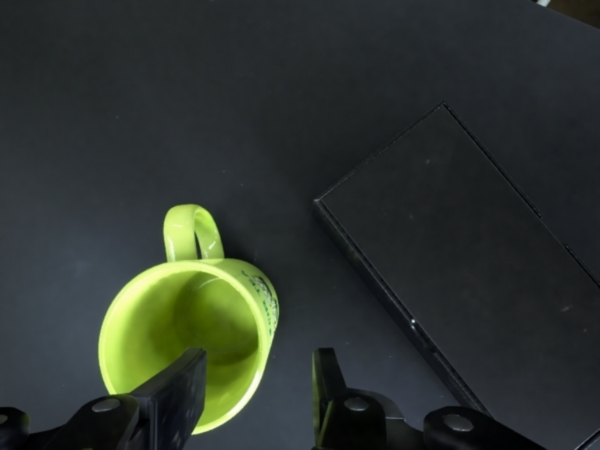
Depth-wise, the surface at 169,200 or the black box located at 373,275: which comes first?

the black box located at 373,275

Which one is more distant from the lens: the surface at 431,238 or the surface at 269,295?

the surface at 269,295

Estimate the distance that separates the black box located at 373,275 and the surface at 19,96. I need it in centimetres.

32.6 centimeters

